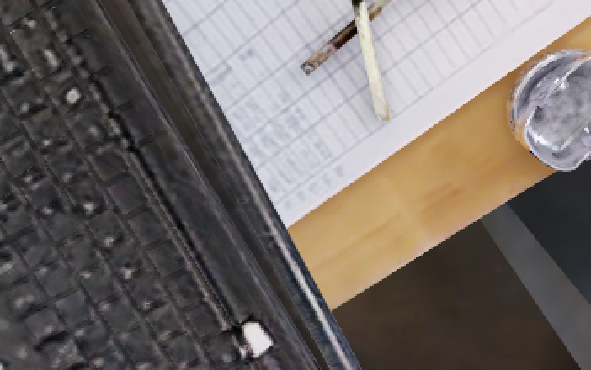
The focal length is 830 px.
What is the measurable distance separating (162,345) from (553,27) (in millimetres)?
344

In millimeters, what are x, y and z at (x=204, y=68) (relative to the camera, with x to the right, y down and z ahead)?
(-64, -83, 582)

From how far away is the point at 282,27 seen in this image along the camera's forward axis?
22.65 inches

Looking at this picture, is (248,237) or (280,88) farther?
(280,88)

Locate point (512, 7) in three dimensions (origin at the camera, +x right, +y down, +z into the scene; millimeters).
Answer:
(145, -119, 574)

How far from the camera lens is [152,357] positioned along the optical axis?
16.77 inches

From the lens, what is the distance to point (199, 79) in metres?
0.385

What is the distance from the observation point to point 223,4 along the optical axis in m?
0.570

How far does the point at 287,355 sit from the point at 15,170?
0.167 meters

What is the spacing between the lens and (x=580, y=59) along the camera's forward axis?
0.564 meters

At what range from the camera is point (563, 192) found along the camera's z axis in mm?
855

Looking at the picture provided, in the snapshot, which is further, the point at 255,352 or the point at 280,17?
the point at 280,17

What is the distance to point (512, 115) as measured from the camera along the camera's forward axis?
0.588 m

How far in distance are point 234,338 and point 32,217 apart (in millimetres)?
120

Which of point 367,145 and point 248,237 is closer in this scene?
point 248,237

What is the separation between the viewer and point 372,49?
1.855 ft

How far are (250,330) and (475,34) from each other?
0.912 feet

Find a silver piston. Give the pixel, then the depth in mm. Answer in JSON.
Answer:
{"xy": [548, 91], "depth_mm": 565}
